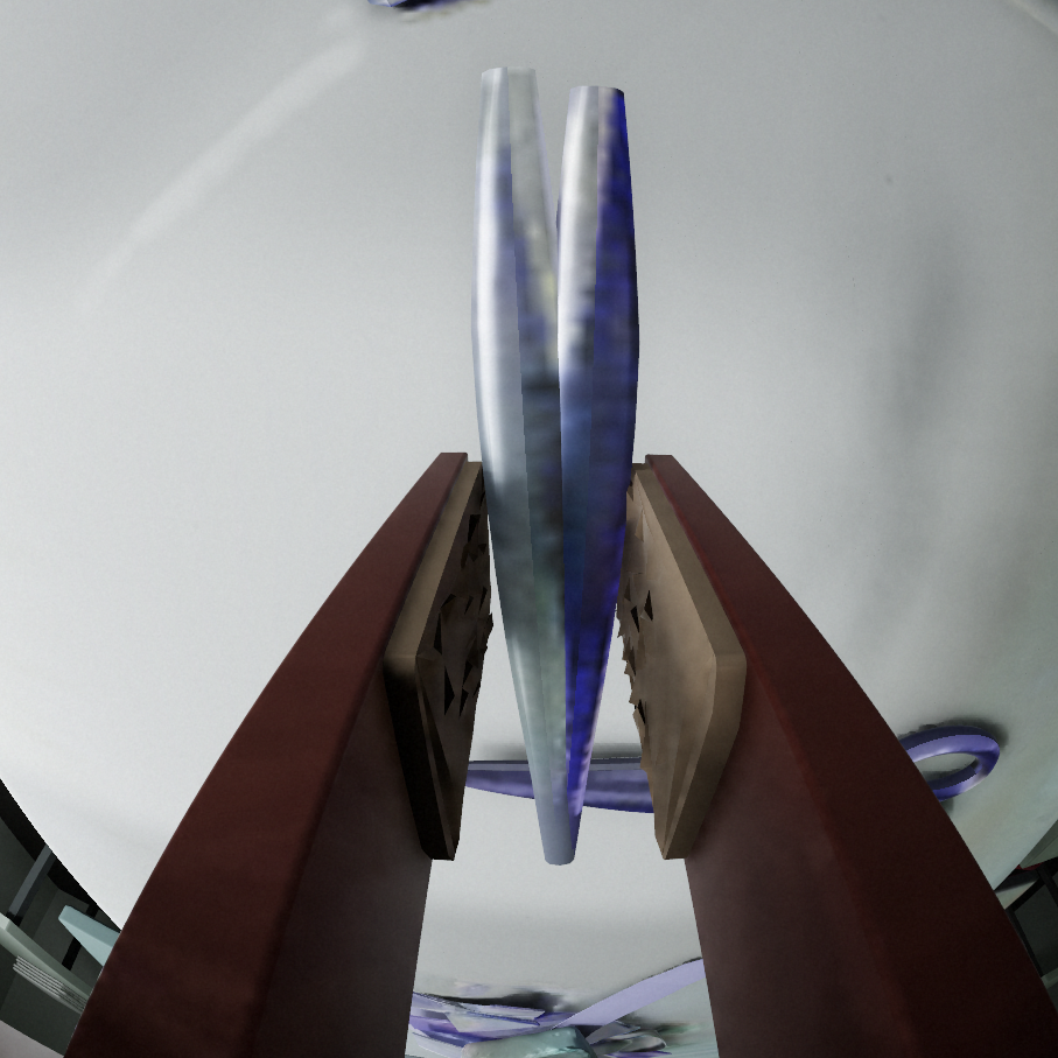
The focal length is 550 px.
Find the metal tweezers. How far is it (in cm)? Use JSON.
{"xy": [573, 310], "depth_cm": 5.2}
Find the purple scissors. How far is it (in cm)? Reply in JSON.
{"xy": [972, 745], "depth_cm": 17.0}
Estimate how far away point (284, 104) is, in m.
0.084
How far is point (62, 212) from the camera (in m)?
0.088
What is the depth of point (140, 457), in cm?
12.5
